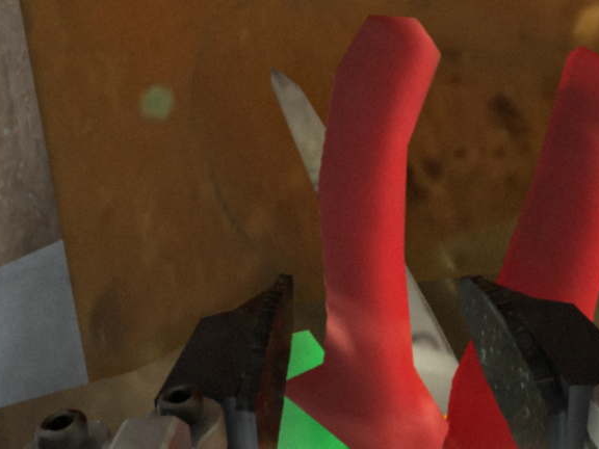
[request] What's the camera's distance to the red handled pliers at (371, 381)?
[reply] Roughly 14.9 centimetres.
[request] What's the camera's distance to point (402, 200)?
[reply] Roughly 15.3 centimetres.
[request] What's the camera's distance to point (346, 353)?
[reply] Roughly 15.1 centimetres.
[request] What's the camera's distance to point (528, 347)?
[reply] Roughly 8.3 centimetres.
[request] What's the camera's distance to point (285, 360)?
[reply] Roughly 10.9 centimetres.
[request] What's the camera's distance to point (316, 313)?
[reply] Roughly 18.0 centimetres.
